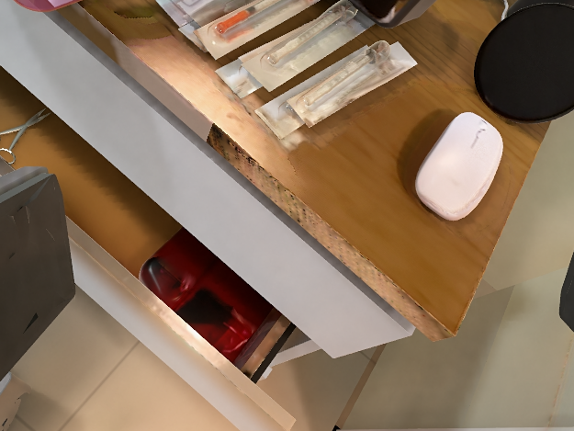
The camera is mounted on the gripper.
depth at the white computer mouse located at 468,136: 36.7 centimetres
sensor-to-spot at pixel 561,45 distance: 40.0 centimetres
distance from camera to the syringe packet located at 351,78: 35.7 centimetres
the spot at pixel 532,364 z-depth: 76.7 centimetres
